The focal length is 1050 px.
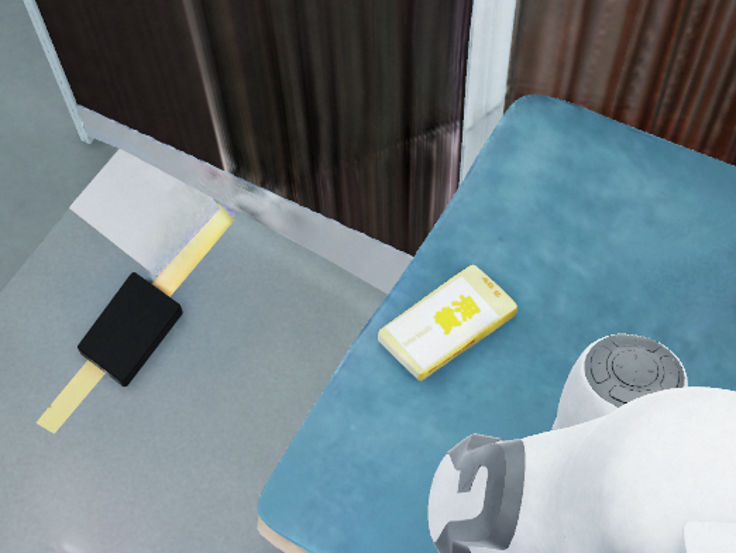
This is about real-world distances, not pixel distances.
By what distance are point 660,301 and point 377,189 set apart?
63.0 centimetres

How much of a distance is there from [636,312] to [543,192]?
20.0 centimetres

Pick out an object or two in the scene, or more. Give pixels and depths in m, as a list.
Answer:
- black block (120,332): 2.055 m
- yellow box (467,320): 1.212 m

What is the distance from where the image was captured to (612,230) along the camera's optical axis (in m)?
1.294

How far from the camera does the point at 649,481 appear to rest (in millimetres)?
410

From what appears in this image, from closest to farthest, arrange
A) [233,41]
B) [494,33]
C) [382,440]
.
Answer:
[382,440], [494,33], [233,41]

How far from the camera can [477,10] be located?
4.211 ft

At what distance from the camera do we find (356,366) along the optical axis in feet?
3.960

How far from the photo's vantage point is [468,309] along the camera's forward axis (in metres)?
1.220

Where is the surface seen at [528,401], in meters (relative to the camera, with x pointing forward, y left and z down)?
(1.175, -0.178, 0.139)

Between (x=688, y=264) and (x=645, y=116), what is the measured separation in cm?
24.9

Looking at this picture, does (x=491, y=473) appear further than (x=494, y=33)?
No

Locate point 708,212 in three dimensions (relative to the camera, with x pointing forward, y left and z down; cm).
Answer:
(130.3, -41.9, -7.9)

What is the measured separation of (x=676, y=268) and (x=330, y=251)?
2.853 feet

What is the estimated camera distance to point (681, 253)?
4.173 ft

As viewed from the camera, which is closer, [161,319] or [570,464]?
[570,464]

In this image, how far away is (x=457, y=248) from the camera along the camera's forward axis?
1.288 meters

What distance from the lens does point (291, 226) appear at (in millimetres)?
2035
